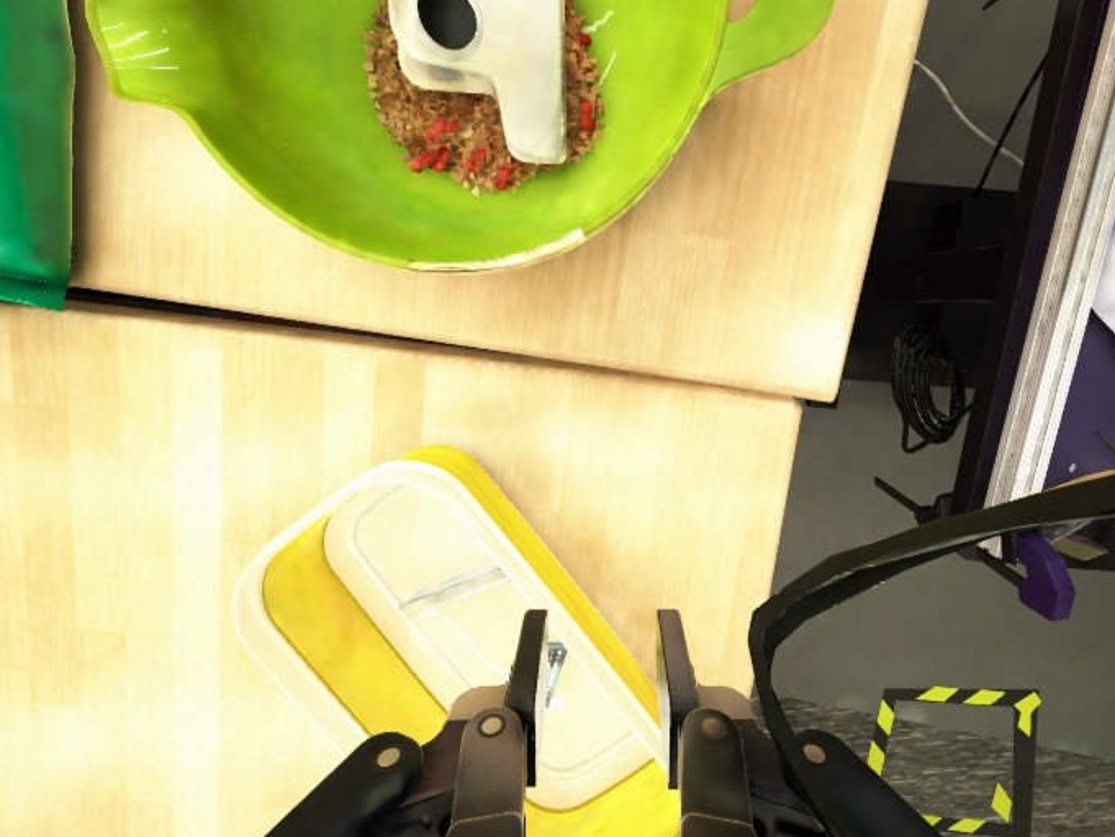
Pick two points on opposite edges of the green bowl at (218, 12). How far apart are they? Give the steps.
Real size ≈ 20.5 cm
Edges: (110, 87), (725, 87)
Apparent size = 725 - 110 = 615 px
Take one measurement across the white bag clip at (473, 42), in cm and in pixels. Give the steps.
Real size ≈ 6.9 cm
Edges: (397, 43), (564, 41)
Apparent size = sqrt((564 - 397)^2 + (43 - 41)^2) = 167 px
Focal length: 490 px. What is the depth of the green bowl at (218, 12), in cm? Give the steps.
Depth = focal length * real size / apparent size = 490 * 20.5 / 615 = 16.3 cm
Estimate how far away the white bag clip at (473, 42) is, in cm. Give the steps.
Depth = focal length * real size / apparent size = 490 * 6.9 / 167 = 20.2 cm
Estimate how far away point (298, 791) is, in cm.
29.8
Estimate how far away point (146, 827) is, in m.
0.298
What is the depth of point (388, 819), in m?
0.089
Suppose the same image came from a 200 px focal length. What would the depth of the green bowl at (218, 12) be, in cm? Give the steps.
Depth = focal length * real size / apparent size = 200 * 20.5 / 615 = 6.7 cm
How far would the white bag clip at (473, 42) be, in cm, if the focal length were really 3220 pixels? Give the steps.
Depth = focal length * real size / apparent size = 3220 * 6.9 / 167 = 133.0 cm
